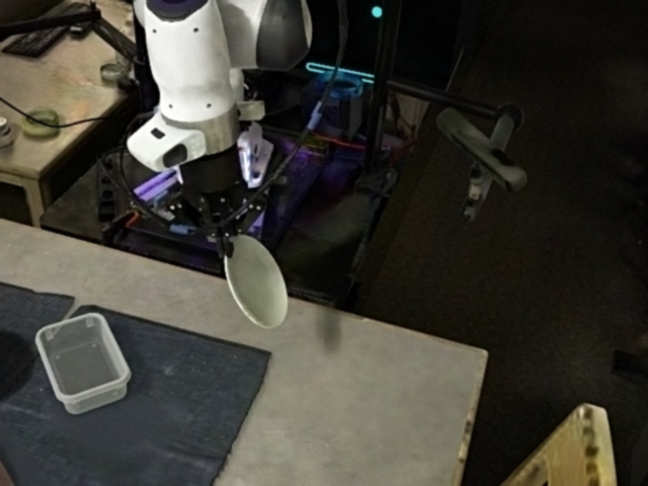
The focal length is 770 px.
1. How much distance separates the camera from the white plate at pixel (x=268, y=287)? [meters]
Around 1.10 m.
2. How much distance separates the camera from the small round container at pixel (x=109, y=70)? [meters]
Around 2.52 m.
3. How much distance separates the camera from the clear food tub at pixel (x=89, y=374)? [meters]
Around 1.14 m.
